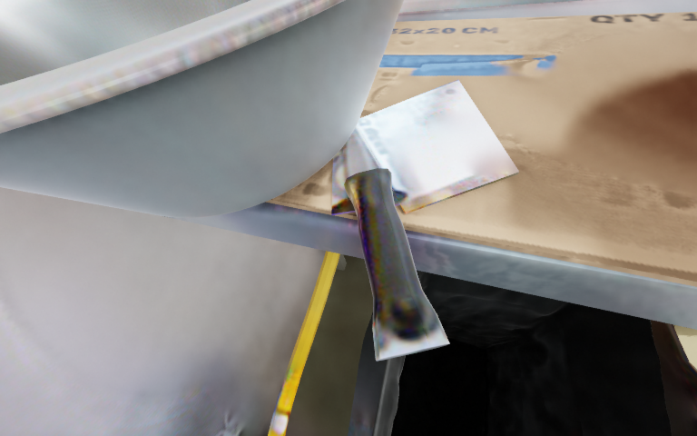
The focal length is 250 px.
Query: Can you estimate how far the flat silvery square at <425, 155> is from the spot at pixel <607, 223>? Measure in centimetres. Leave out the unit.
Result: 8.6
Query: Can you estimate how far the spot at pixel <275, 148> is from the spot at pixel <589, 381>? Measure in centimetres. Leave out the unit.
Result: 48.8
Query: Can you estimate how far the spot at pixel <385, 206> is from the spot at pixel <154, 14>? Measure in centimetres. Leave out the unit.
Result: 24.8
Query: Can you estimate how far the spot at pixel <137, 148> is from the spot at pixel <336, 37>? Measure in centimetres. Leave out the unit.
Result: 6.0
